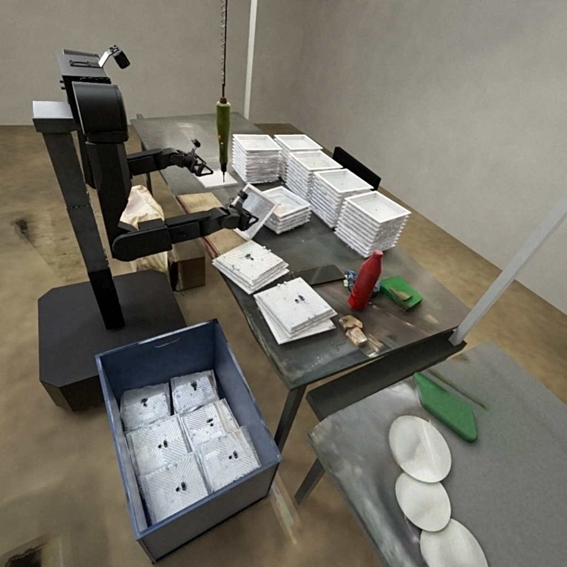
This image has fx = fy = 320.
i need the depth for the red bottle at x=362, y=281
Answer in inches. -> ~41.3 inches
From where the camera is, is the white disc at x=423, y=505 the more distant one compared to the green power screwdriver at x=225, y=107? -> No
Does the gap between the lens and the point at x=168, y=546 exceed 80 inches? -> No
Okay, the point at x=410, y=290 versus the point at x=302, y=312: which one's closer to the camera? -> The point at x=302, y=312
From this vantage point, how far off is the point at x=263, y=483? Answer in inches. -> ~45.8 inches
